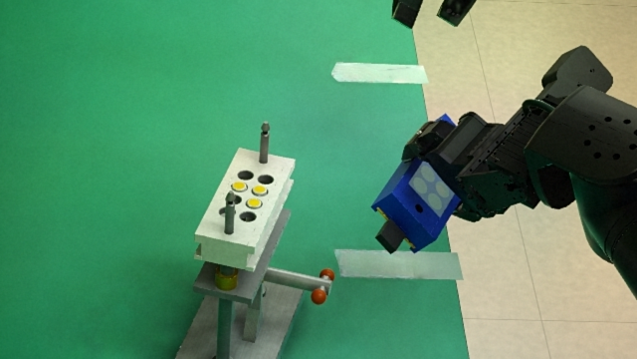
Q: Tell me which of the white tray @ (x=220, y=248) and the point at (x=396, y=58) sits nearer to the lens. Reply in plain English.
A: When the white tray @ (x=220, y=248) and the point at (x=396, y=58) are compared by distance to the camera, the closer is the white tray @ (x=220, y=248).
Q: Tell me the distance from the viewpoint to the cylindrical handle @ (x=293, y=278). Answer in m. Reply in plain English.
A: The image puts the cylindrical handle @ (x=293, y=278) at a depth of 1.57 metres.
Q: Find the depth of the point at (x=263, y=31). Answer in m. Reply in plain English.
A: The point at (x=263, y=31) has a depth from the camera of 2.15 metres.
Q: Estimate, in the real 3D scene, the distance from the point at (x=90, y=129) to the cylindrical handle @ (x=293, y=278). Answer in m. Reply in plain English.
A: Going straight from the point at (x=90, y=129) to the cylindrical handle @ (x=293, y=278) covers 0.47 metres.
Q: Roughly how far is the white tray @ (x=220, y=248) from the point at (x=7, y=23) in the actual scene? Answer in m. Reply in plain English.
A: The segment joining the white tray @ (x=220, y=248) and the point at (x=7, y=23) has a length of 0.77 metres.
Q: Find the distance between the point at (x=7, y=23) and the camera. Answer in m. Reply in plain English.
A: The point at (x=7, y=23) has a depth from the camera of 2.11 metres.
